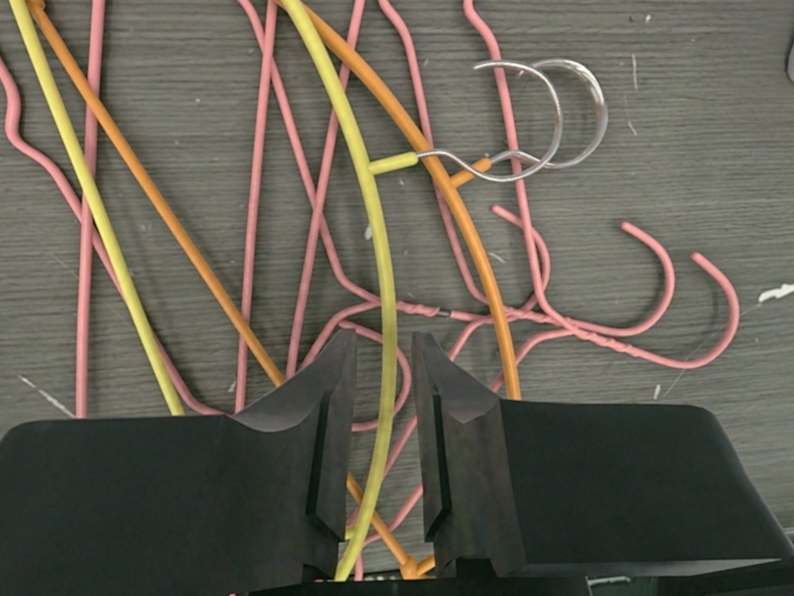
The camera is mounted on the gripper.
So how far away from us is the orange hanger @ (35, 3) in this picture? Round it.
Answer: 6 inches from the camera.
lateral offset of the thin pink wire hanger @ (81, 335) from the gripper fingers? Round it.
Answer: About 5 inches to the left.
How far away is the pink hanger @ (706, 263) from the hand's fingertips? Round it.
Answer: About 7 inches from the pink hanger @ (706, 263).
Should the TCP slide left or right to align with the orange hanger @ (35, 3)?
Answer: My answer: left.
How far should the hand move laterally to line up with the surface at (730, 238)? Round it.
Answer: Close to 7 inches to the right.
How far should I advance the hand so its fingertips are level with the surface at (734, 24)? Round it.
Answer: The surface at (734, 24) is 6 inches ahead.
